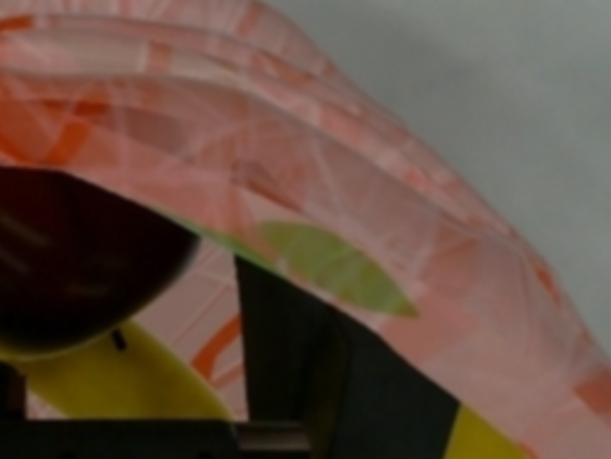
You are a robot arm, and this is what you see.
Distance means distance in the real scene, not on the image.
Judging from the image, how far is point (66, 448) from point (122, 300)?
2.4in

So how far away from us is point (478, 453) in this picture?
8.5in

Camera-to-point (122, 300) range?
6.4in

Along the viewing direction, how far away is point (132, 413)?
8.5in

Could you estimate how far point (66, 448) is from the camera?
4.1in

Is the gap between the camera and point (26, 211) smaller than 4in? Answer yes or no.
No

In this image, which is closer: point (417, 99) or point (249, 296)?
Point (249, 296)

